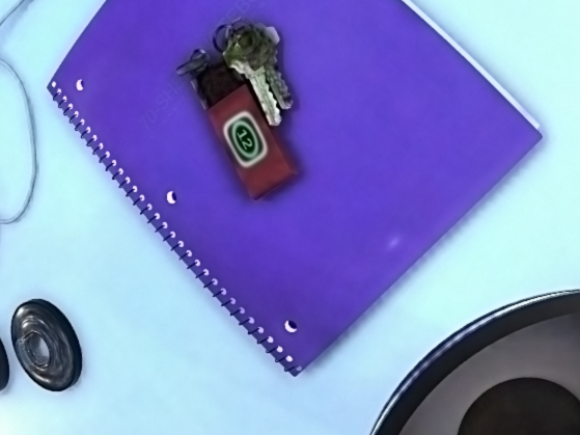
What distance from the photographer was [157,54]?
319 millimetres

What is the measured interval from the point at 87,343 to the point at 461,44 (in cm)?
33.7

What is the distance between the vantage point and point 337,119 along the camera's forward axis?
287mm

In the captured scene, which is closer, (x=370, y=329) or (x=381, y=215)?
(x=381, y=215)

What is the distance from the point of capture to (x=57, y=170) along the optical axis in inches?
14.66

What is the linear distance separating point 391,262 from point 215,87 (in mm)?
142

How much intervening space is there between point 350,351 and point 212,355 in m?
0.10

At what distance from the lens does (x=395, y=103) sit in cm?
27.6

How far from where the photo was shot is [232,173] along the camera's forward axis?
1.022 ft

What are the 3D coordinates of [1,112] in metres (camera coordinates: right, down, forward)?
(-0.241, -0.082, 0.388)

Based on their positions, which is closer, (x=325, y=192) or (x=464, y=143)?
(x=464, y=143)

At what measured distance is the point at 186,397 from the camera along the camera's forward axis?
0.36 meters

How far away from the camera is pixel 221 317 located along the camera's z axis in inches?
13.42

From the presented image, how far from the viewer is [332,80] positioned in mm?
285

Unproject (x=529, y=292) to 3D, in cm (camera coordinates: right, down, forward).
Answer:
(13.5, 4.4, 27.6)

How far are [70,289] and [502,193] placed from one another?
12.39 inches

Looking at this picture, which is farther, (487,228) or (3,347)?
(3,347)
